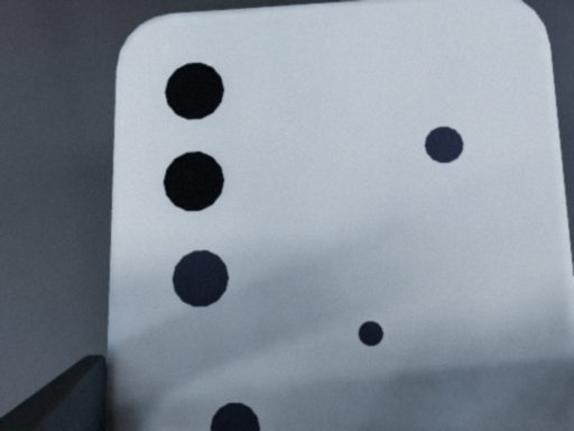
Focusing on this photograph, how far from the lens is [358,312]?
4.30 inches

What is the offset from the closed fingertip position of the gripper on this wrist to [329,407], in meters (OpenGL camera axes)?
(-0.002, -0.003, 0.005)

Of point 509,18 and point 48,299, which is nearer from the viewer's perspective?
point 509,18

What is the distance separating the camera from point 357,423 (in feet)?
0.348

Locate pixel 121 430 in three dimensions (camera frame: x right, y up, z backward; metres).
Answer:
(-0.028, -0.036, -0.110)

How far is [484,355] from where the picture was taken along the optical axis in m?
0.106

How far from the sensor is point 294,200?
0.114 m

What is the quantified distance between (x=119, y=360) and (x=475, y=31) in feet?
0.280

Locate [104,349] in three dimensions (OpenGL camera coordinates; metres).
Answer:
(-0.057, -0.042, -0.203)

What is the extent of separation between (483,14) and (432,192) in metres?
0.034

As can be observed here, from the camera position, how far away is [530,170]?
11.1cm

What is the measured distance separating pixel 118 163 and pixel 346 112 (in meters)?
0.043

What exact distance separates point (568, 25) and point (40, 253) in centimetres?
18.9

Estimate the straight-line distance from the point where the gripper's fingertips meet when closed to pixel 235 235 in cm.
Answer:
3.1

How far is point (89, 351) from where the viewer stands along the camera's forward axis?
203mm

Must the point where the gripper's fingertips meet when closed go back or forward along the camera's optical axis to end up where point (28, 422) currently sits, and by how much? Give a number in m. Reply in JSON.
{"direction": "back", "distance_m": 0.026}

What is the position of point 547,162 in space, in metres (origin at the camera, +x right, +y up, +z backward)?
(0.044, 0.009, -0.111)

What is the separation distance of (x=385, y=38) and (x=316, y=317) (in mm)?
51

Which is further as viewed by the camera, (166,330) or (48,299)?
(48,299)

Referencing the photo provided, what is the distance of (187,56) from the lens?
0.121 metres

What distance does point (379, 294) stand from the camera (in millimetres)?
109

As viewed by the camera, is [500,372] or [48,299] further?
[48,299]

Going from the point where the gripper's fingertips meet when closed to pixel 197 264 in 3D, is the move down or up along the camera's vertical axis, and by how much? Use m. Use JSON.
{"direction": "up", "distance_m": 0.020}

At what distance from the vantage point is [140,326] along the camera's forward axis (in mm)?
113

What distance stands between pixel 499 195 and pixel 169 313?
0.197 ft
